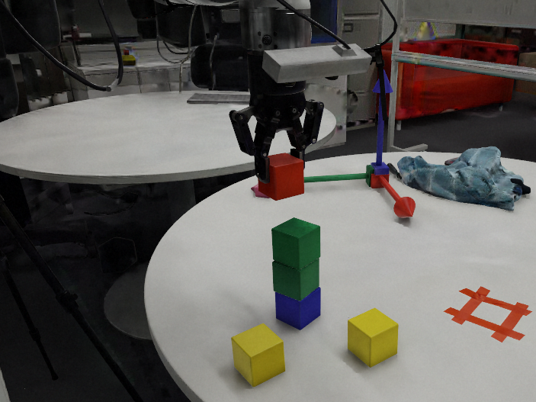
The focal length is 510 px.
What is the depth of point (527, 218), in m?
1.11
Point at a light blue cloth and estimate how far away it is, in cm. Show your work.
Pixel: (473, 184)
Endpoints: (398, 161), (523, 182)
Size in pixels = √((523 − 398)² + (182 − 161)²) = 127 px
True size ≈ 30.4 cm
Depth = focal length × true size ÷ size in pixels = 510 × 30.4 ÷ 127 = 122.1 cm
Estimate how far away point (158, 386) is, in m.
1.67
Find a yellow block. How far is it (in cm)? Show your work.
Pixel: (253, 346)
Endpoints: (247, 330), (271, 378)
Size in pixels = √((271 − 247)² + (378 − 330)²) = 54 px
True size ≈ 6.8 cm
Depth = focal length × true size ÷ size in pixels = 510 × 6.8 ÷ 54 = 64.2 cm
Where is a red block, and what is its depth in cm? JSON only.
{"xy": [292, 170], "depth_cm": 70.7}
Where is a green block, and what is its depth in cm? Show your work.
Pixel: (289, 244)
Endpoints: (272, 244), (320, 243)
Size in pixels = √((320 − 272)² + (244 − 243)²) = 48 px
True size ≈ 6.7 cm
Depth = focal length × true size ÷ size in pixels = 510 × 6.7 ÷ 48 = 71.2 cm
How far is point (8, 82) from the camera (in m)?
2.00
